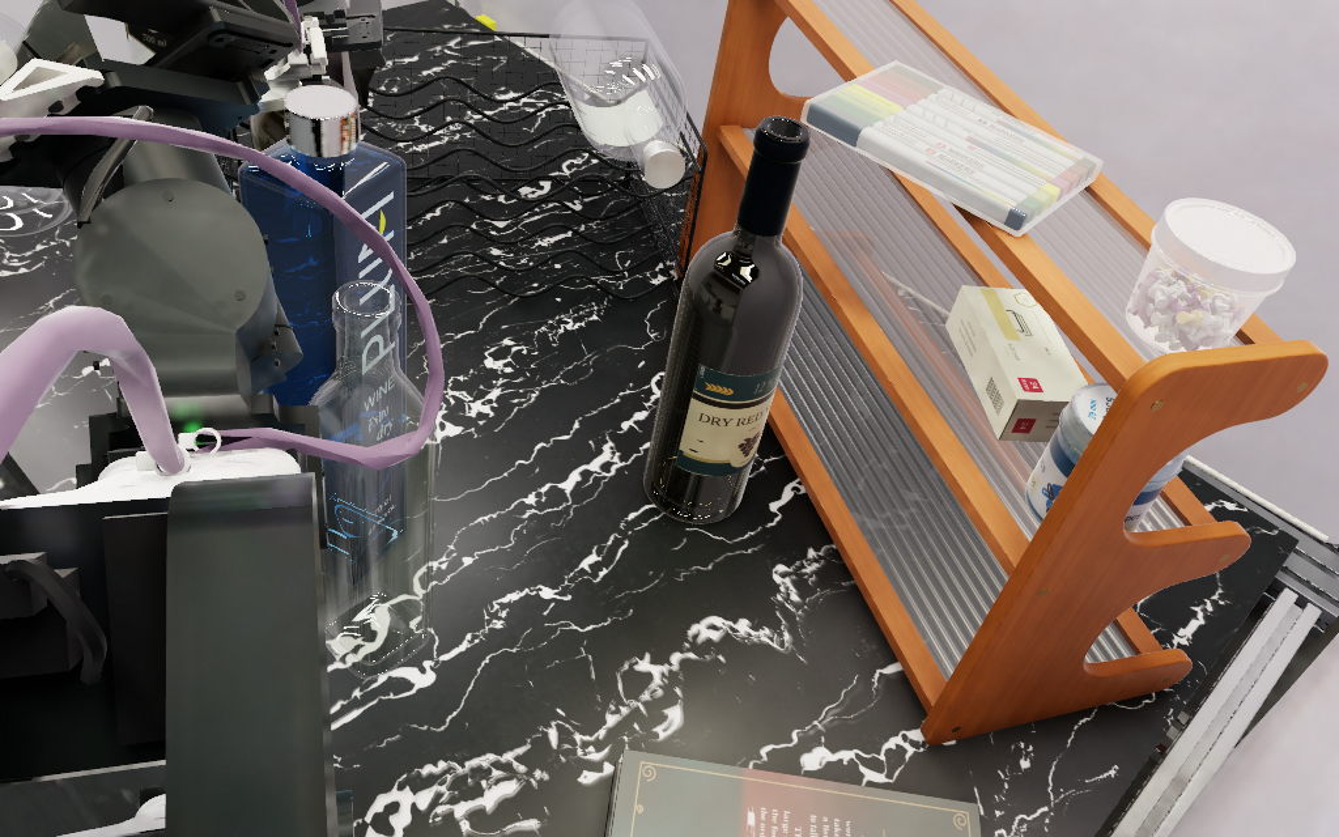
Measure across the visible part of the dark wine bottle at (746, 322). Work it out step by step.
Actual size ≈ 7.3 cm
Endpoints: (678, 302), (792, 336)
Size in pixels = sqrt((792 - 678)^2 + (336 - 302)^2) = 119 px
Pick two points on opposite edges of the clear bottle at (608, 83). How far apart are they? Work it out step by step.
Actual size ≈ 8.7 cm
Endpoints: (570, 104), (665, 52)
Size in pixels = sqrt((665 - 570)^2 + (104 - 52)^2) = 108 px
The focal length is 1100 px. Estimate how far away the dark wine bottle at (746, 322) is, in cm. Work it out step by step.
Depth = focal length * actual size / size in pixels = 1100 * 7.3 / 119 = 67.5 cm
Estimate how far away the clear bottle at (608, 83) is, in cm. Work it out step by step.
Depth = focal length * actual size / size in pixels = 1100 * 8.7 / 108 = 88.6 cm
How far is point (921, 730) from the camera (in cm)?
67.7
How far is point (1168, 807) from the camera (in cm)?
70.1
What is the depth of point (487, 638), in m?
0.682
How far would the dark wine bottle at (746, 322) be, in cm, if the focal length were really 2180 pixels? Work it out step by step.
Depth = focal length * actual size / size in pixels = 2180 * 7.3 / 119 = 133.7 cm
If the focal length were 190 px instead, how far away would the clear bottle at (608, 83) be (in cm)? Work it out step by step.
Depth = focal length * actual size / size in pixels = 190 * 8.7 / 108 = 15.3 cm
